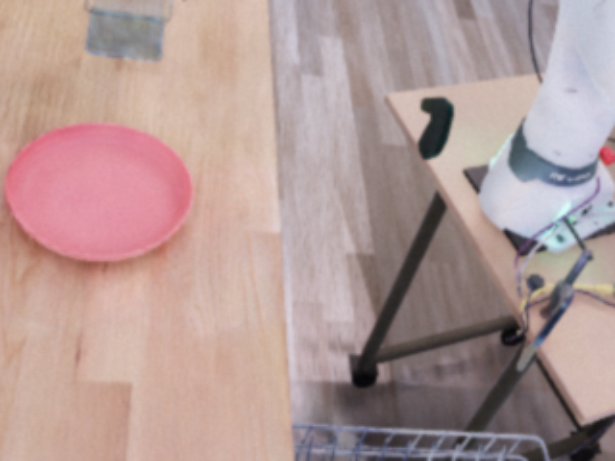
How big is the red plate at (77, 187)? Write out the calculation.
True size ≈ 19.6 cm
Edges: (5, 192), (193, 192)
Size in pixels = 193 − 5 = 188 px
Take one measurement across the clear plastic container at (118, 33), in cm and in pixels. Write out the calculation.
True size ≈ 10.7 cm
Edges: (82, 7), (170, 19)
Size in pixels = √((170 − 82)² + (19 − 7)²) = 89 px
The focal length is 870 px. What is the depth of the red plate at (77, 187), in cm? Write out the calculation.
Depth = focal length × true size ÷ size in pixels = 870 × 19.6 ÷ 188 = 90.7 cm
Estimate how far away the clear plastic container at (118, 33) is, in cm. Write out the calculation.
Depth = focal length × true size ÷ size in pixels = 870 × 10.7 ÷ 89 = 104.6 cm
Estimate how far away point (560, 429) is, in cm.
198.0
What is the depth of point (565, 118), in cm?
113.5
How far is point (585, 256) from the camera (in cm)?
108.6
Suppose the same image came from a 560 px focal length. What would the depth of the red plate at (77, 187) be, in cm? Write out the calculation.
Depth = focal length × true size ÷ size in pixels = 560 × 19.6 ÷ 188 = 58.4 cm
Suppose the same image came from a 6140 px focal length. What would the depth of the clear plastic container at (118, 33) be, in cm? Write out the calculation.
Depth = focal length × true size ÷ size in pixels = 6140 × 10.7 ÷ 89 = 738.2 cm
